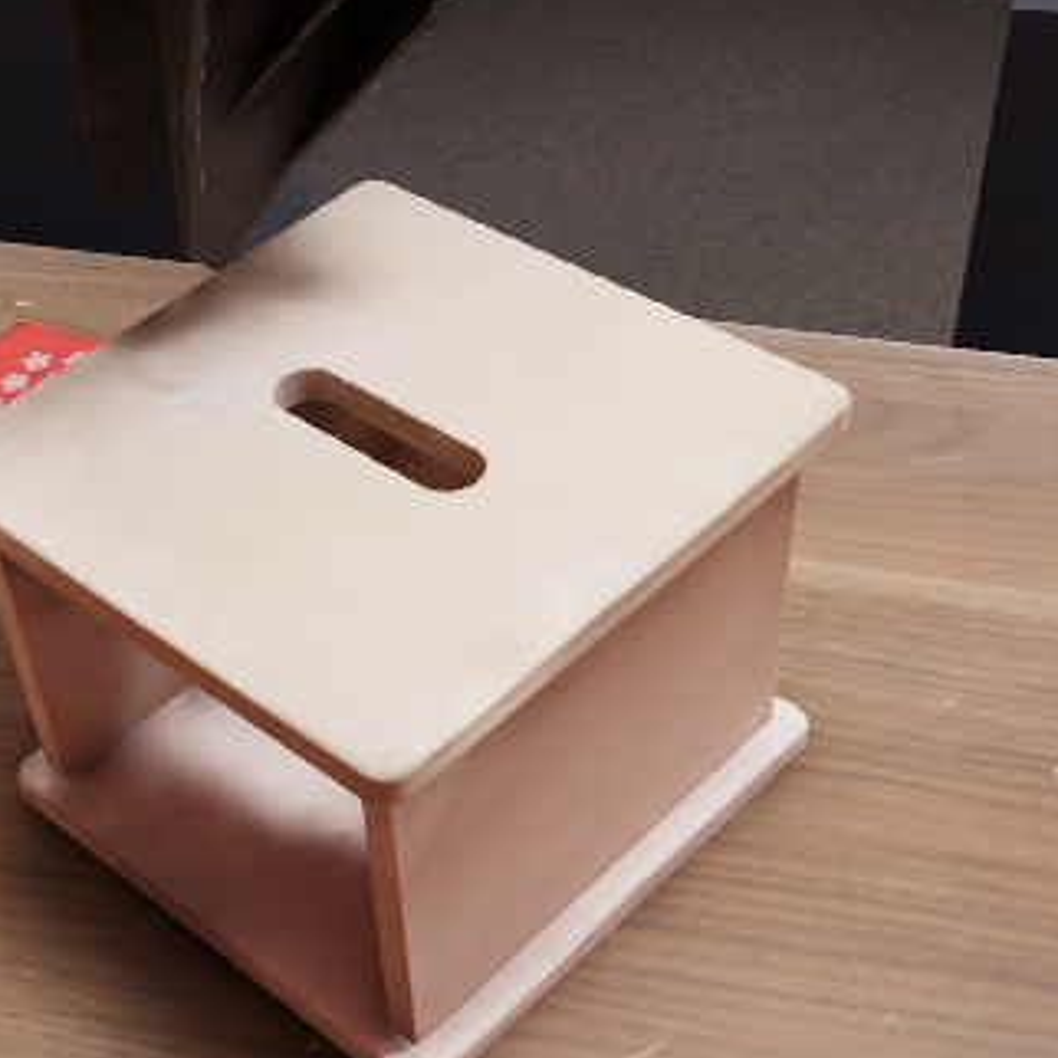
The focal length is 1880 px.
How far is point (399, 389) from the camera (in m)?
0.42
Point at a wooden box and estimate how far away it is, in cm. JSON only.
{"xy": [432, 675], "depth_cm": 36.1}
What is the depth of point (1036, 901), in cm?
44.9
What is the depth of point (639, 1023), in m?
0.44
